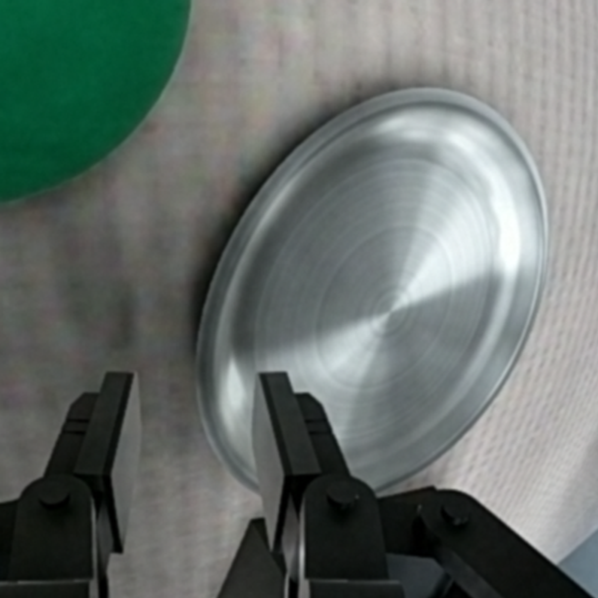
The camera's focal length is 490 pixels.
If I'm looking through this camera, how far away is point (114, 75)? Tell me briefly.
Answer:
Estimated at 1.9in.
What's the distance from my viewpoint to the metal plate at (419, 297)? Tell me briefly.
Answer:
Approximately 6.6in.
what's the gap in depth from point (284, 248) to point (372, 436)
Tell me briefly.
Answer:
About 2.0in further away.
